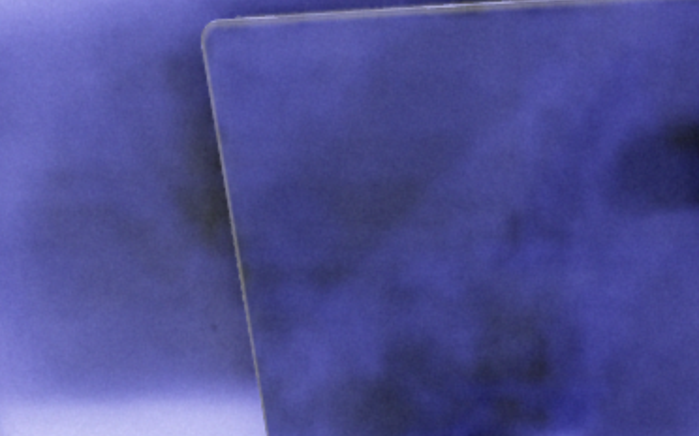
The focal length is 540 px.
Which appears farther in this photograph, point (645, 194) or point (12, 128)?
point (12, 128)

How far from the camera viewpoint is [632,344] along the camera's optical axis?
83 mm

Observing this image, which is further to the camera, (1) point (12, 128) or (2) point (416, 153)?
(1) point (12, 128)

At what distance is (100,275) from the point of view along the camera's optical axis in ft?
0.350

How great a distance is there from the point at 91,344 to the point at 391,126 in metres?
0.077

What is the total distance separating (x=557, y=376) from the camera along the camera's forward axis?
0.086 metres

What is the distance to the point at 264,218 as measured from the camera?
0.277ft

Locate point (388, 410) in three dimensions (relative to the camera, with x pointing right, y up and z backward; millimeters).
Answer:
(7, -34, -92)

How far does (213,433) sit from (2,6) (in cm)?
8.7

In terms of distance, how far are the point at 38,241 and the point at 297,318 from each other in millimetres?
54

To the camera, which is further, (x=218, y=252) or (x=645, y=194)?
(x=218, y=252)

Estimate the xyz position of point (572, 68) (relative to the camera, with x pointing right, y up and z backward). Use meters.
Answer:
(0.031, 0.021, -0.072)

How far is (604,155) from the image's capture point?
75 millimetres

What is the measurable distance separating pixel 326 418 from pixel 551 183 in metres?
0.055

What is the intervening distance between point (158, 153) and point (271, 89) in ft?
0.100

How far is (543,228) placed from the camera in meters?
0.079

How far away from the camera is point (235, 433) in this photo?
11.4 centimetres

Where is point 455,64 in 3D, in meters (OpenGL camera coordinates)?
(0.015, 0.021, -0.074)

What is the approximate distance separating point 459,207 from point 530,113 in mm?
17

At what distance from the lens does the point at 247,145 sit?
0.267 feet

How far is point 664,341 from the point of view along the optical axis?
3.23 inches
